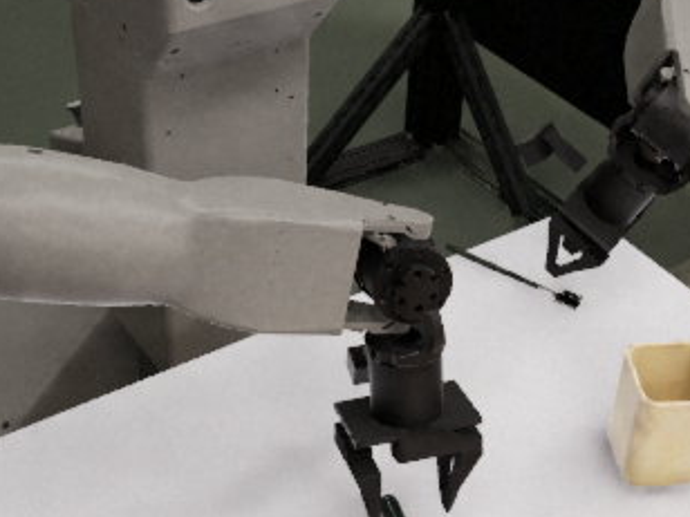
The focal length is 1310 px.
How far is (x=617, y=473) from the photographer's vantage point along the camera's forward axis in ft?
3.817

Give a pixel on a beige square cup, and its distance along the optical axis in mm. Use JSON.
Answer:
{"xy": [679, 377], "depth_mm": 1167}

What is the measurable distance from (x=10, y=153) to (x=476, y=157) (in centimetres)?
191.4

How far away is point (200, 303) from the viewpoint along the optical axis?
923 millimetres

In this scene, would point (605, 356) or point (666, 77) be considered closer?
point (666, 77)

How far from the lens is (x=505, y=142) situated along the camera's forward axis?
259.6cm

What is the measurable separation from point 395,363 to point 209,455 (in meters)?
0.269

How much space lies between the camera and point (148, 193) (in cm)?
91.1

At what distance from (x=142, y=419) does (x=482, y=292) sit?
1.237 ft

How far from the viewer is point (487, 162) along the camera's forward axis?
8.972 ft

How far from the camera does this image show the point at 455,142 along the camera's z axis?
9.155 feet

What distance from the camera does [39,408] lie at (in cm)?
163.5

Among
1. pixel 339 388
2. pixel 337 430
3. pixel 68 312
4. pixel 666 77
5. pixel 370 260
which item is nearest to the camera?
pixel 370 260

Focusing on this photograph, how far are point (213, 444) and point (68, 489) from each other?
128mm

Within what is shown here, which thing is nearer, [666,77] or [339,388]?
[666,77]

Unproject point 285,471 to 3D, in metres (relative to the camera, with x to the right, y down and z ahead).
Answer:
(-0.051, 0.186, 1.157)

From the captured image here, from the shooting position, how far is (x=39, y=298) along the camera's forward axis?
3.005 ft

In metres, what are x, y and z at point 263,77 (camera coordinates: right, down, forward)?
(-0.080, -0.179, 1.305)
